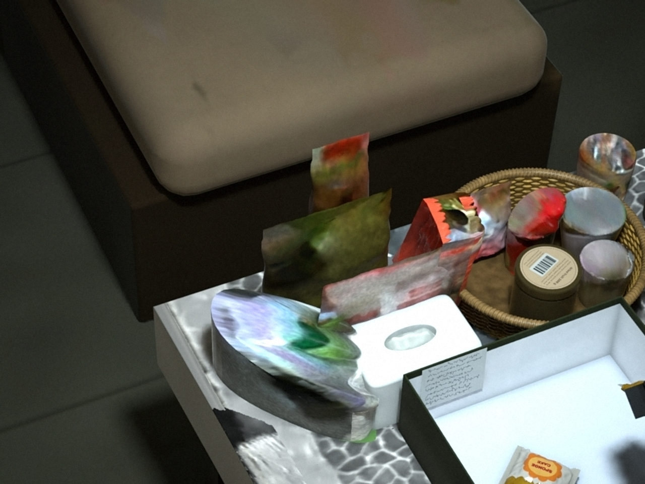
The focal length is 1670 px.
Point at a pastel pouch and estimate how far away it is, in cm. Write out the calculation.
Pixel: (290, 381)
Endpoints: (211, 335), (364, 386)
Apparent span = √((364 − 211)² + (386 − 335)²) = 161 px
Actual span ≈ 21.9 cm
Depth = focal length × actual span / apparent span = 1670 × 21.9 / 161 = 227.2 cm
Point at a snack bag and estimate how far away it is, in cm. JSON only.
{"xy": [367, 301], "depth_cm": 221.0}
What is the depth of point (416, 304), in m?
2.264
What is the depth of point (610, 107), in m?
3.339
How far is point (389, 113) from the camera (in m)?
2.755
